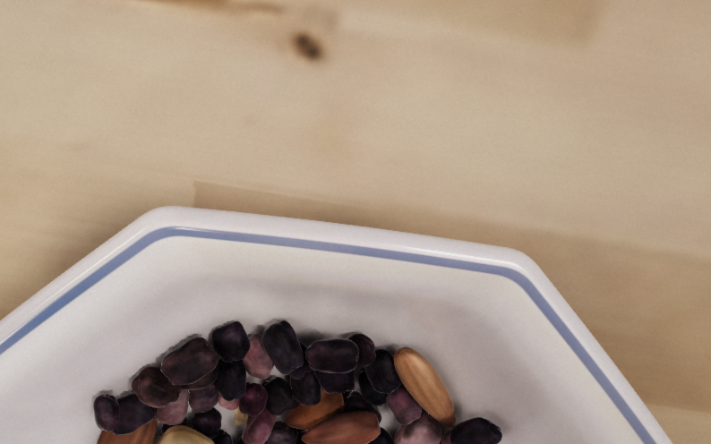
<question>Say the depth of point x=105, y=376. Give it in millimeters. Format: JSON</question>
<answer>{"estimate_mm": 126}</answer>
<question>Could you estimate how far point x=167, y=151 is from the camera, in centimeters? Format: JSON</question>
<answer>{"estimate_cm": 14.2}</answer>
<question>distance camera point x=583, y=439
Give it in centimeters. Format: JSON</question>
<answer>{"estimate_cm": 12.3}</answer>
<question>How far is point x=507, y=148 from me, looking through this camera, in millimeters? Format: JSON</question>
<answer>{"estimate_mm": 150}</answer>
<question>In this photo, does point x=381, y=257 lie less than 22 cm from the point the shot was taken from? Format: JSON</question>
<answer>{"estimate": true}</answer>
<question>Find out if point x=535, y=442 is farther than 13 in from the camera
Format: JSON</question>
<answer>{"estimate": false}</answer>
